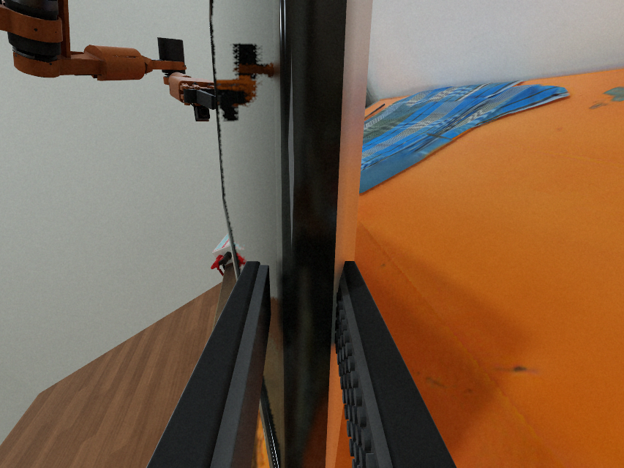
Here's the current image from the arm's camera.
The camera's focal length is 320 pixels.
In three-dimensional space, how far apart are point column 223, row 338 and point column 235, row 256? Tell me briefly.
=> Around 29.2 centimetres.
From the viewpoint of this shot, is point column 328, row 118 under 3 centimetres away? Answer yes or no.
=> No.
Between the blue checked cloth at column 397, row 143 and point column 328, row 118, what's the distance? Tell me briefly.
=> Just about 65.4 centimetres.
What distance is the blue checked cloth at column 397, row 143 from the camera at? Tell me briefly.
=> Maybe 67.6 centimetres.
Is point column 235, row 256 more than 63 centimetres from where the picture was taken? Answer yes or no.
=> No.
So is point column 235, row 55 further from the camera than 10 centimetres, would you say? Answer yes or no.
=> Yes.
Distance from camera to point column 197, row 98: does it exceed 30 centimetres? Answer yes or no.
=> Yes.
